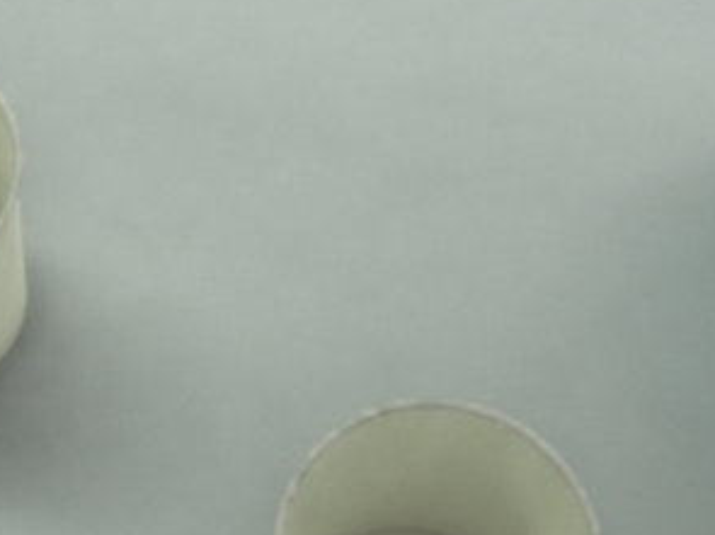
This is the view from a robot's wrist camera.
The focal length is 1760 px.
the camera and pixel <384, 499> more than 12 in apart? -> Yes.
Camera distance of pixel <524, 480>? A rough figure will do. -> Roughly 17 in.
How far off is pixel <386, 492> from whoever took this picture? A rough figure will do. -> Roughly 18 in.
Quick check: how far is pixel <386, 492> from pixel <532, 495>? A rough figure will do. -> Roughly 2 in.
